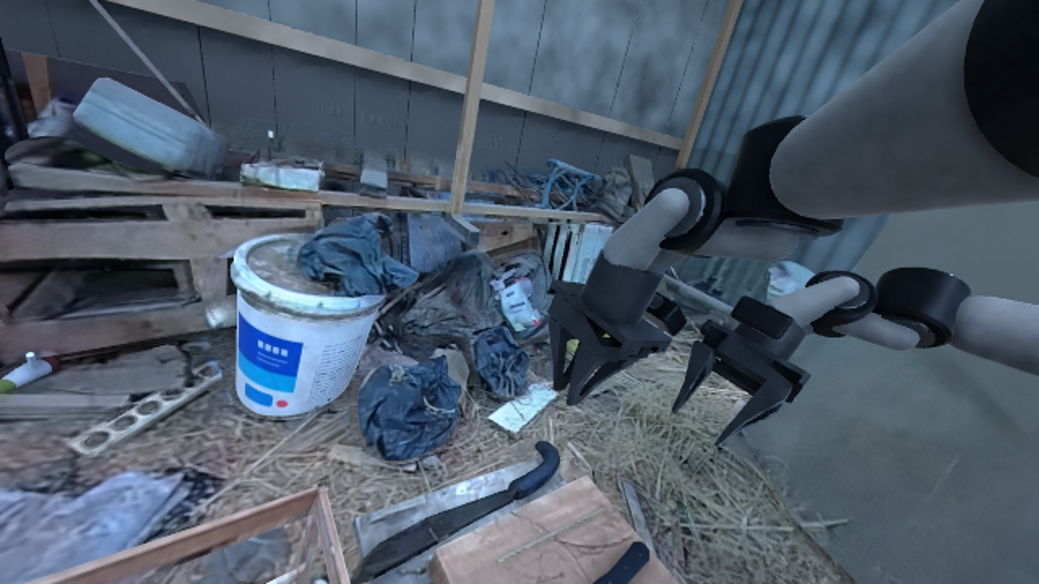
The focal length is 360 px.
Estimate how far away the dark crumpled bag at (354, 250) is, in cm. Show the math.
Physical size ~ 16.0 cm
Opposite edges: (349, 217), (361, 293)
Size in pixels = sqrt((361 - 349)**2 + (293 - 217)**2) = 77 px
Depth = focal length * physical size / size in pixels = 360 * 16.0 / 77 = 74.8 cm
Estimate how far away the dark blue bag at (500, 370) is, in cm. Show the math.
Physical size ~ 19.7 cm
Opposite edges: (500, 326), (500, 395)
Size in pixels = 395 - 326 = 69 px
Depth = focal length * physical size / size in pixels = 360 * 19.7 / 69 = 102.8 cm
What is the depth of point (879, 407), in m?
0.782
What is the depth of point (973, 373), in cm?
69.9
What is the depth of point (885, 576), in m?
0.691
